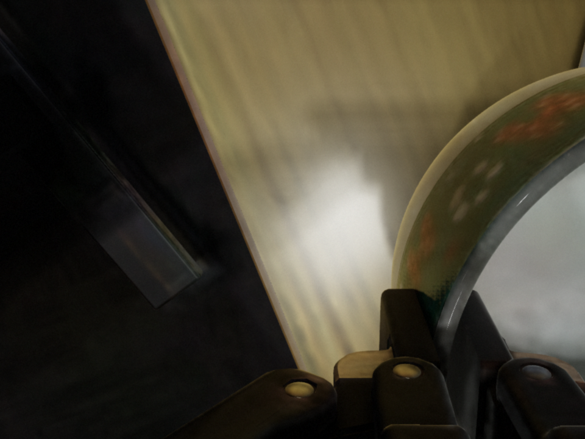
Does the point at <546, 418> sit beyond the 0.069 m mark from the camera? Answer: yes
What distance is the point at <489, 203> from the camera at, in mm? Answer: About 144 mm from the camera.
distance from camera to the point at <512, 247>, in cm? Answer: Looks like 22.6 cm.
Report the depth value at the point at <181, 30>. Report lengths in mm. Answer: It's roughly 229 mm from the lens.
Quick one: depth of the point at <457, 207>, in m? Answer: 0.157 m, roughly.
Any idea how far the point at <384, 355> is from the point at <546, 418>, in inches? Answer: About 1.5 in apart.
